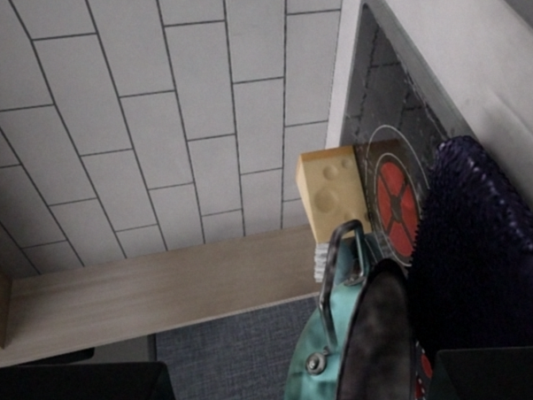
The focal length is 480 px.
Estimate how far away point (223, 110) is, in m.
0.344
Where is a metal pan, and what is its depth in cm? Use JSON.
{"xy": [379, 350], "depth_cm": 21.2}
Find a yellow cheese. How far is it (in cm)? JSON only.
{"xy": [328, 197], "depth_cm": 30.4}
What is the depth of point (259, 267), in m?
0.453
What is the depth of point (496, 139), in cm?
16.6
